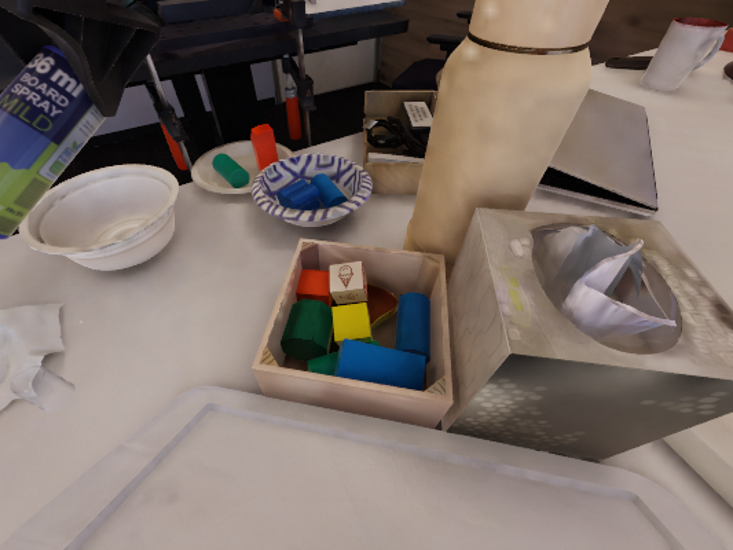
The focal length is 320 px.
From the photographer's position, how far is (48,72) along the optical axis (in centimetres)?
19.8

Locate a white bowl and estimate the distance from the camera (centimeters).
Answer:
(77, 220), 34.5 centimeters

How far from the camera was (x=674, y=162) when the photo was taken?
1.761 ft

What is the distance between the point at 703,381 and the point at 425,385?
15.7cm

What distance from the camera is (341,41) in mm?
473

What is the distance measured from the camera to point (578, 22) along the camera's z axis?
0.578ft

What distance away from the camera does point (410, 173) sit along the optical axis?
16.72 inches

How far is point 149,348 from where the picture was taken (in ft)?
0.896

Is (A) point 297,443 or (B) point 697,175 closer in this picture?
(A) point 297,443

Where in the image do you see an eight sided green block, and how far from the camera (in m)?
[303,344], 0.249 m

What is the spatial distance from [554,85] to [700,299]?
133 mm

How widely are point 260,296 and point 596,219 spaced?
0.920ft

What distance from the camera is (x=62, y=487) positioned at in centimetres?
20.1

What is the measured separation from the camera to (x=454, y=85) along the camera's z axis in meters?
0.209

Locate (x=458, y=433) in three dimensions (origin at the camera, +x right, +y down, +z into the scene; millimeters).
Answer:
(65, 115, 237)

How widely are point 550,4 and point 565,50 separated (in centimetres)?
2.6

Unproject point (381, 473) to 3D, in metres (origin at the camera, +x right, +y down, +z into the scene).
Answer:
(0.008, 0.121, 0.195)

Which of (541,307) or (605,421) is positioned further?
(605,421)

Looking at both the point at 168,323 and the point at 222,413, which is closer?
the point at 222,413
